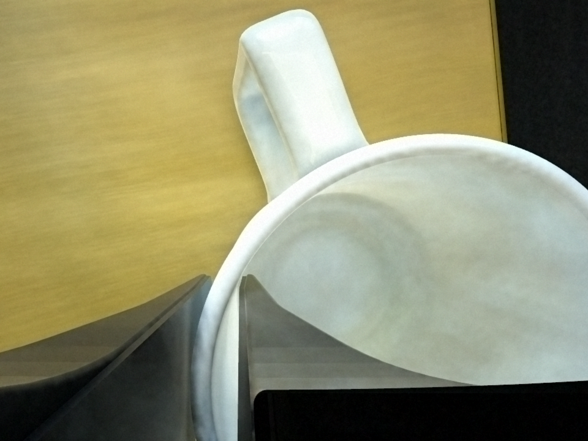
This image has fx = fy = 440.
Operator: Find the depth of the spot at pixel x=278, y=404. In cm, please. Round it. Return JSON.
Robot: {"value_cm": 6}
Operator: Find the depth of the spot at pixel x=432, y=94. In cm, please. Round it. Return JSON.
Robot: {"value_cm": 18}
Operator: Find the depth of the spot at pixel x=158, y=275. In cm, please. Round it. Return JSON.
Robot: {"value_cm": 16}
